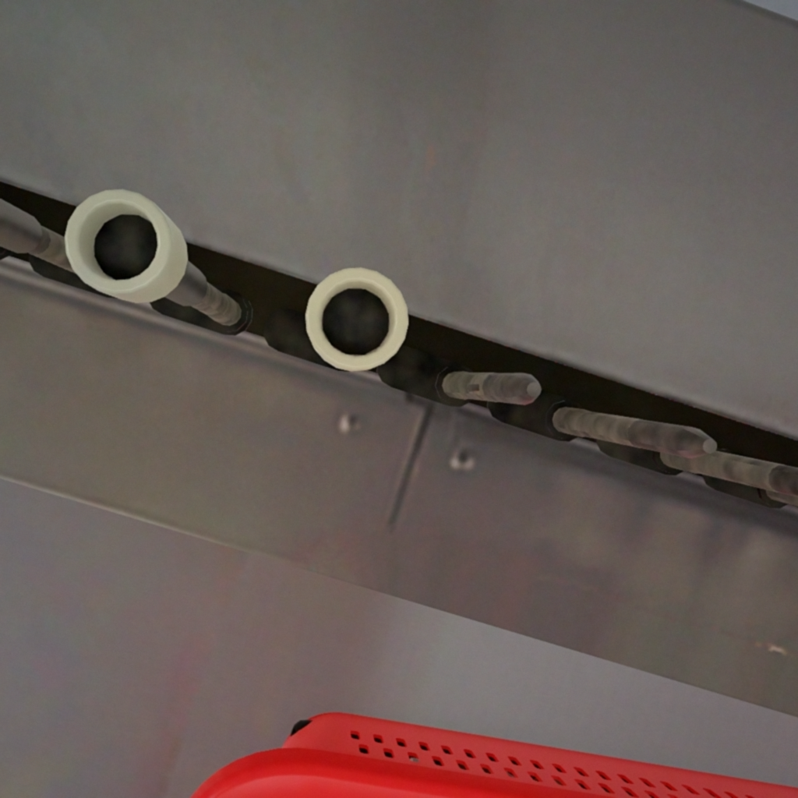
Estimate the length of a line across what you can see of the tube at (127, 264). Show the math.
Physical size: about 2.1 cm
Endpoints: (101, 291), (172, 221)
Size in pixels = sqrt((172 - 101)^2 + (291 - 221)^2) = 100 px
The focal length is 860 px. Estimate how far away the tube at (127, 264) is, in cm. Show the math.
Distance from the camera = focal length * physical size / size in pixels = 860 * 2.1 / 100 = 18.1 cm
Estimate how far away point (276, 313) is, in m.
0.370
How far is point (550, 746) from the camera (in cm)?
54.4
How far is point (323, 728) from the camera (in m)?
0.493
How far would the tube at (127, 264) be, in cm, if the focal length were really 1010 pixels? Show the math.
Distance from the camera = focal length * physical size / size in pixels = 1010 * 2.1 / 100 = 21.2 cm
